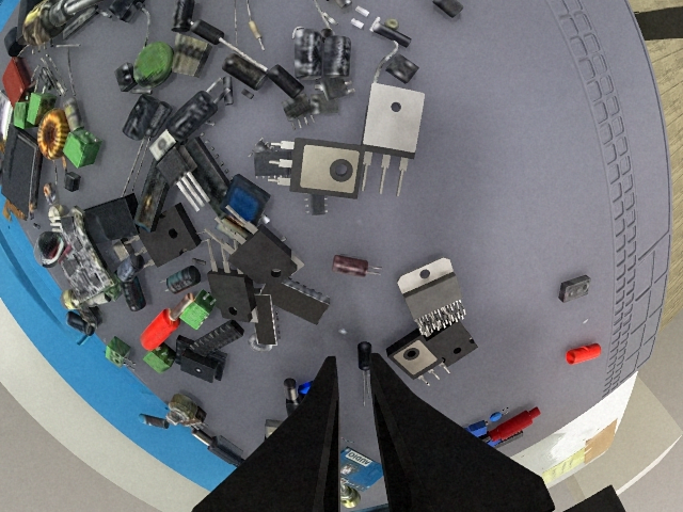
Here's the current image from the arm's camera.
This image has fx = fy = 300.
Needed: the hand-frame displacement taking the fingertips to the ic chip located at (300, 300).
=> 0.7 inches to the left; 1.0 inches up; 0.3 inches forward.
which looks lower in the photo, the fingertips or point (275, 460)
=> Point (275, 460).
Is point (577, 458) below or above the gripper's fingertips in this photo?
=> Below.
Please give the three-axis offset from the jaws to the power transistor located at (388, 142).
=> 0.4 inches to the right; 3.0 inches up; 0.2 inches forward.
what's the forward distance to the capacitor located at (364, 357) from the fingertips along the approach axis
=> Approx. 0.2 inches.
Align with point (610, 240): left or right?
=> Right.
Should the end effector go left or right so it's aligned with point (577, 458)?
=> Right.
